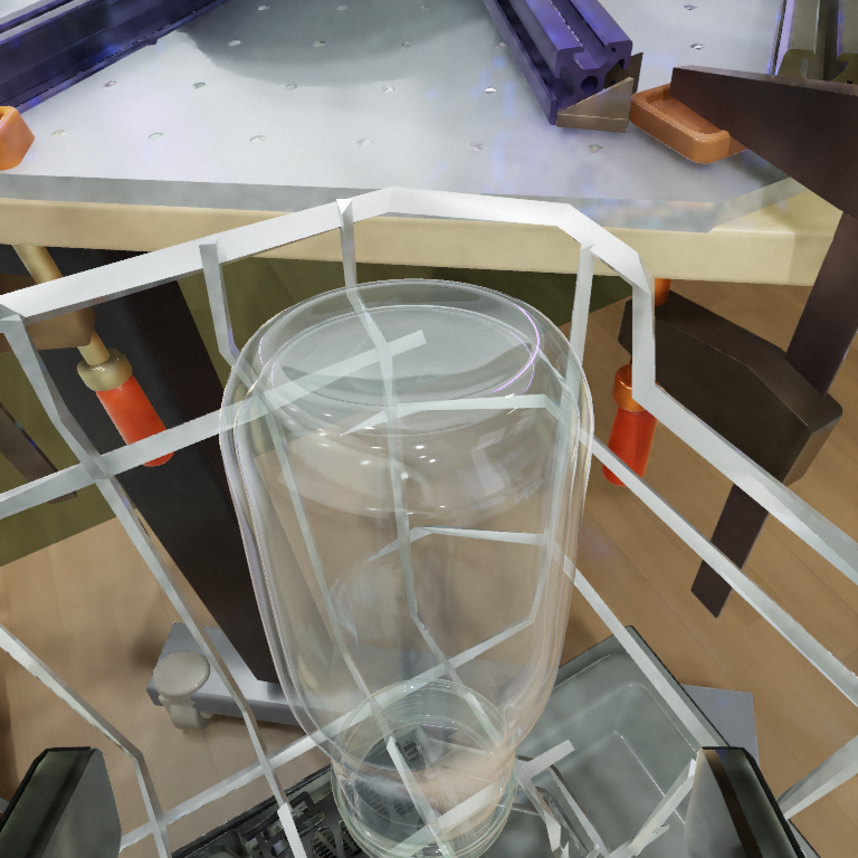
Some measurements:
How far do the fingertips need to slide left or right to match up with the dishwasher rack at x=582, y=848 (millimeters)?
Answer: right: 96 millimeters
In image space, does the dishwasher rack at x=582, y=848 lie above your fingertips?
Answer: no
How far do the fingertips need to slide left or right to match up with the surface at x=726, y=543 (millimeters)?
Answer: right: 134 millimeters
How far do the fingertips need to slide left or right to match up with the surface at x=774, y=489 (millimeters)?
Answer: right: 72 millimeters
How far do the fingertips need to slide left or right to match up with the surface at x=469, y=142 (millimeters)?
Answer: right: 17 millimeters
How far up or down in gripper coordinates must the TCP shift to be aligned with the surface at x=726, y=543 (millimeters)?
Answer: down: 90 millimeters
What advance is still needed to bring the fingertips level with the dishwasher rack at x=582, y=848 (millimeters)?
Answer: 174 millimeters
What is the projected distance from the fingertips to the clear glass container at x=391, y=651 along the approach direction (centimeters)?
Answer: 1.7 centimeters
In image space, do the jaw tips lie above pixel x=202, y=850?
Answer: yes
